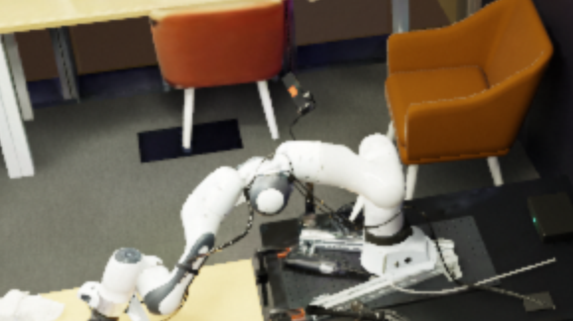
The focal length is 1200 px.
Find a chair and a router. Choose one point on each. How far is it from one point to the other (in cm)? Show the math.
Chair: pixel (439, 90), depth ≈ 475.0 cm
Router: pixel (554, 216), depth ≈ 367.3 cm
Offset across the image ≈ 56.2 cm
Depth offset = 475.0 - 367.3 = 107.7 cm
Straight-line distance = sqrt(offset across the image^2 + depth offset^2) = sqrt(56.2^2 + 107.7^2) = 121.5 cm
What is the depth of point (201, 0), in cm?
467.5
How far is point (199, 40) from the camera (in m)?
4.697
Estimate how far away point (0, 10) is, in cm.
460.5
